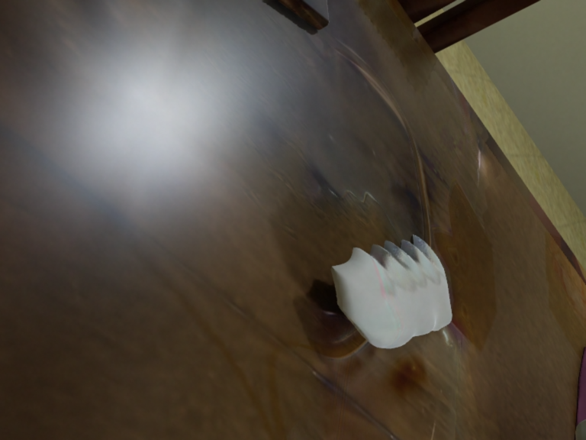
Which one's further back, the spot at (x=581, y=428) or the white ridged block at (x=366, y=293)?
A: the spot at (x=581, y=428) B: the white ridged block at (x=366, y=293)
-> A: the spot at (x=581, y=428)
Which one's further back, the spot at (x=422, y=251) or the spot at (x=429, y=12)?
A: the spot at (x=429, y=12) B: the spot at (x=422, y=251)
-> A: the spot at (x=429, y=12)
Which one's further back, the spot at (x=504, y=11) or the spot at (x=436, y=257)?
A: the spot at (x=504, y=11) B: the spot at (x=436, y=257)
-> A: the spot at (x=504, y=11)
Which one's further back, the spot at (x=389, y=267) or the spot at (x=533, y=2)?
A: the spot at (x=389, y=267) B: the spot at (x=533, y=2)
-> B: the spot at (x=533, y=2)
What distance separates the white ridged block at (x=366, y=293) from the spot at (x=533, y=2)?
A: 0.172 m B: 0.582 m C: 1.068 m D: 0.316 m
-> B: 0.582 m
